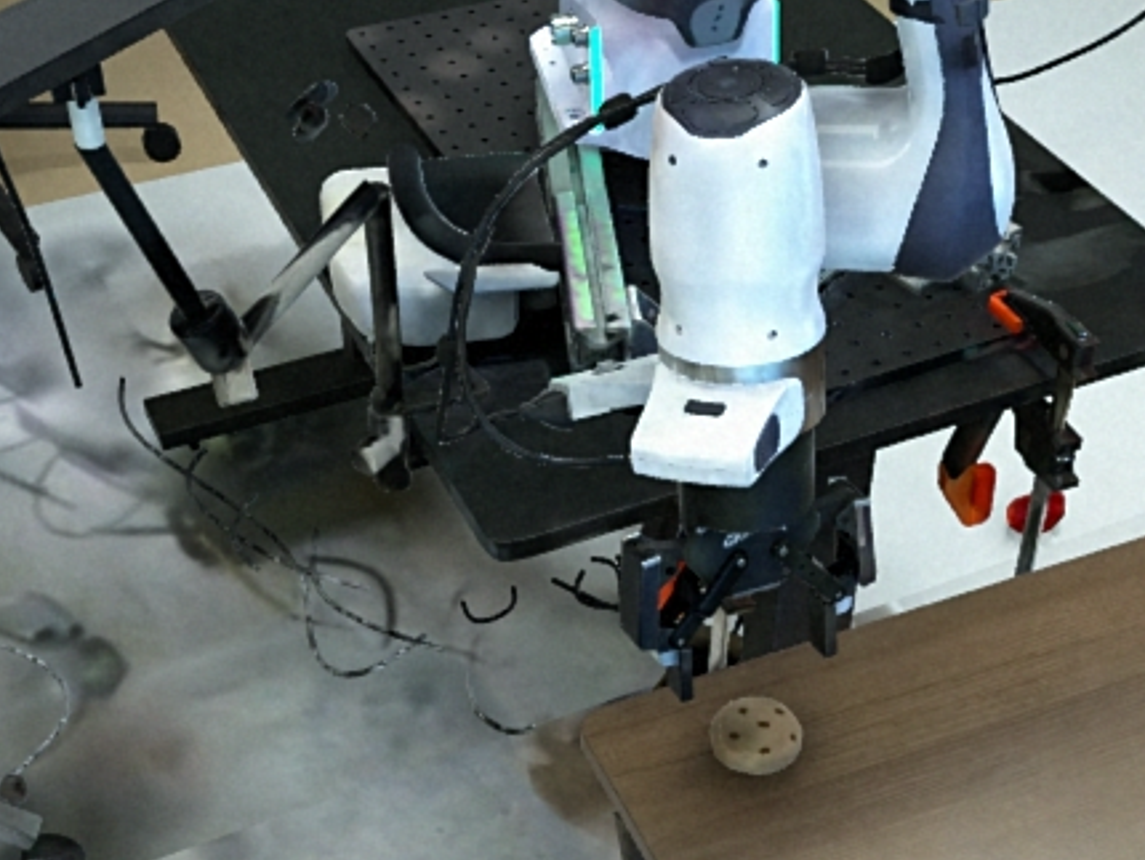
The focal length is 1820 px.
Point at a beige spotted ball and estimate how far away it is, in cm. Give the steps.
Position in the image: (744, 736)
Edge pixels: (711, 736), (801, 736)
Size in pixels = 801 − 711 = 90 px
True size ≈ 5.3 cm
Distance from the camera = focal length × true size ÷ size in pixels = 1820 × 5.3 ÷ 90 = 107.2 cm
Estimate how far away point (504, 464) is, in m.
1.16
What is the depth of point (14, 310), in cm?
251.5
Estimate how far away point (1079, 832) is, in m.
1.06
